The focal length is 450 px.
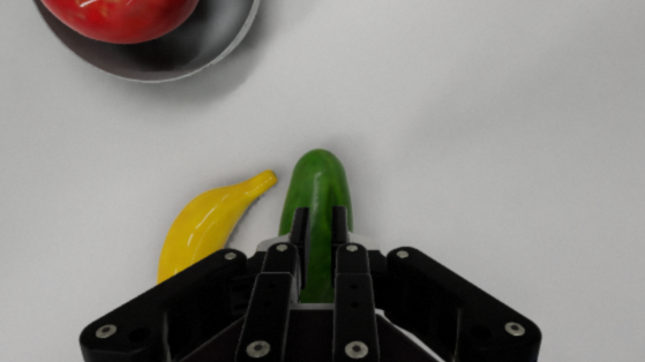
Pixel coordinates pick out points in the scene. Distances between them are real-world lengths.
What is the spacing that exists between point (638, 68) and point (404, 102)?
14.0 cm

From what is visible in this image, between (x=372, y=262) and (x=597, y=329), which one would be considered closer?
(x=372, y=262)

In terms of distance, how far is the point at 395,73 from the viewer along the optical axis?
26.9 cm

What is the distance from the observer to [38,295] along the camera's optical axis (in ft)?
1.015

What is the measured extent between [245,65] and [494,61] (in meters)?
0.150

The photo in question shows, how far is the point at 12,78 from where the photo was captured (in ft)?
0.930

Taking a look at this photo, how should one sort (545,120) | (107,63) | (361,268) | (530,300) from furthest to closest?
(530,300), (545,120), (107,63), (361,268)

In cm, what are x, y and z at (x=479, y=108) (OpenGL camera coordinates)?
(9.6, 4.4, -27.0)

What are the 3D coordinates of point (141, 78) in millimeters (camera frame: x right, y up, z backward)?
(-94, 53, -236)

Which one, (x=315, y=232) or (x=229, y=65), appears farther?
(x=229, y=65)

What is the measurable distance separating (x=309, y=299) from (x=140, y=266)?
0.122 m

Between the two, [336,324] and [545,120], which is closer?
[336,324]

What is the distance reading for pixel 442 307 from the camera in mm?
144

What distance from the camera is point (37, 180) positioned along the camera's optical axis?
0.295 meters

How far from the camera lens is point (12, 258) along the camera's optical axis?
0.306 meters

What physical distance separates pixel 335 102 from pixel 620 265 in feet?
0.689

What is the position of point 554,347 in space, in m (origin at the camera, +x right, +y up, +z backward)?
(0.154, -0.111, -0.295)

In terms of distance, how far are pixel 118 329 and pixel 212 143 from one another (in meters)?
0.168

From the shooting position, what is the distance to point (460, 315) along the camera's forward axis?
0.132 m

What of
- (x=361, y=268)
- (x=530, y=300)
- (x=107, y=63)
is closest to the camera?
(x=361, y=268)

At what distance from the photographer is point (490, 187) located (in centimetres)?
27.8

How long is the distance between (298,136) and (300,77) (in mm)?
36

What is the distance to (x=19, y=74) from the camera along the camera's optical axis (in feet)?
0.927
